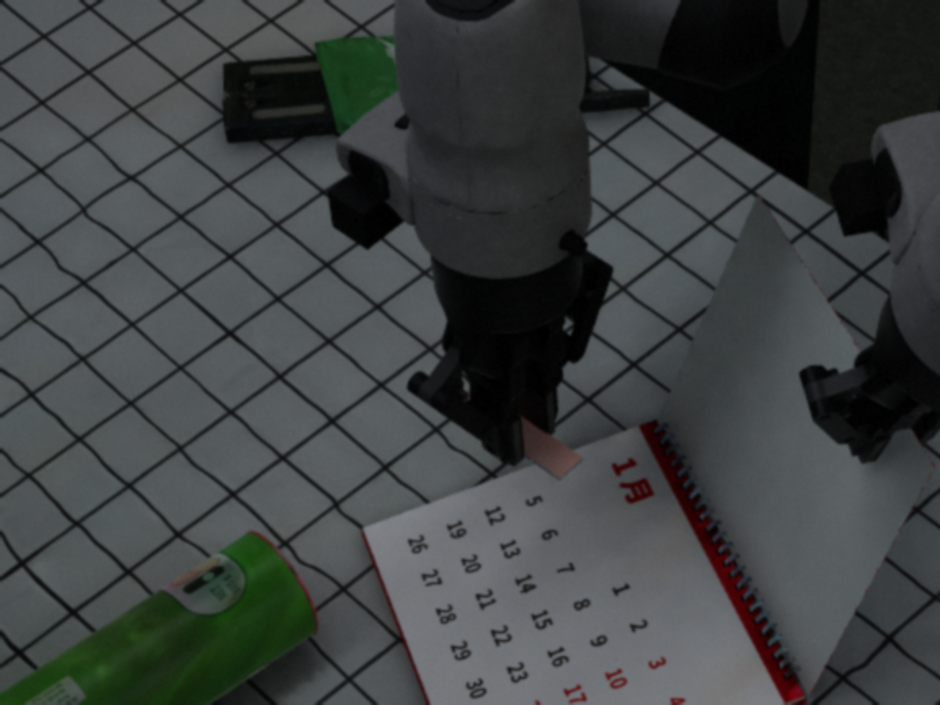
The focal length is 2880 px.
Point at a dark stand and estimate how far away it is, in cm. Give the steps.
Pixel: (273, 110)
Opposite edges: (222, 103), (327, 94)
Apparent span = √((327 - 222)² + (103 - 94)²) = 105 px
Real span ≈ 6.6 cm
Depth = focal length · real span / apparent span = 2880 · 6.6 / 105 = 181.0 cm
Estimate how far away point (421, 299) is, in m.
1.716
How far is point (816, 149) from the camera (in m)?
2.787
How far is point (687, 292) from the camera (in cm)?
171.8
